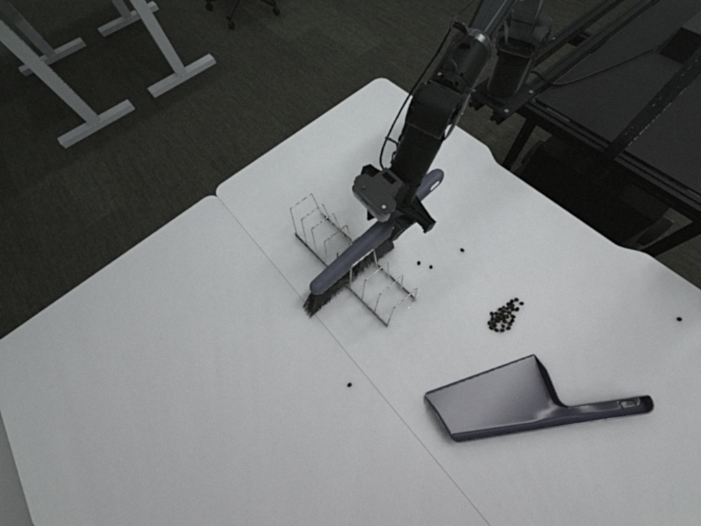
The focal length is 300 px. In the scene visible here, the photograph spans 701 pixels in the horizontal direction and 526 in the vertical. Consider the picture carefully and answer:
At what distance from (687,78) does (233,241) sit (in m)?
0.937

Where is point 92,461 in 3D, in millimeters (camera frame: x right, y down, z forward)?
(-477, 367, 561)

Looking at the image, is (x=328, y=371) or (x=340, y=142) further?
(x=340, y=142)

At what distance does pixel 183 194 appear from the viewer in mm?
1747

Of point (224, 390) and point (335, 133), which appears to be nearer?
point (224, 390)

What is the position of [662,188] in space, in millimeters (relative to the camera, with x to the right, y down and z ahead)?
(699, -167, 682)

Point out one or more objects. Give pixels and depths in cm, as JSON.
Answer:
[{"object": "grey purple dustpan", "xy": [503, 409], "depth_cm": 53.7}, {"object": "silver wire rack", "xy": [376, 315], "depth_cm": 61.3}]

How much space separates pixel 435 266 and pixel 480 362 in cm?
20.9

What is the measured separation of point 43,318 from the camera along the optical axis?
0.685 metres

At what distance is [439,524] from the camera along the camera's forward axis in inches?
19.04

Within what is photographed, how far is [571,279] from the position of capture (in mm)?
622

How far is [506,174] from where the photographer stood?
73.5 centimetres

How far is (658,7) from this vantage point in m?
0.915

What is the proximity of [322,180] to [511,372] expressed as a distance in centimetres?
59.1

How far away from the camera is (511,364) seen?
1.858ft

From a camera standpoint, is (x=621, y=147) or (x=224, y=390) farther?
(x=621, y=147)

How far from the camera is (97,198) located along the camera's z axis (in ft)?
5.859

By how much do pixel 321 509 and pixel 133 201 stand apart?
1.898 meters
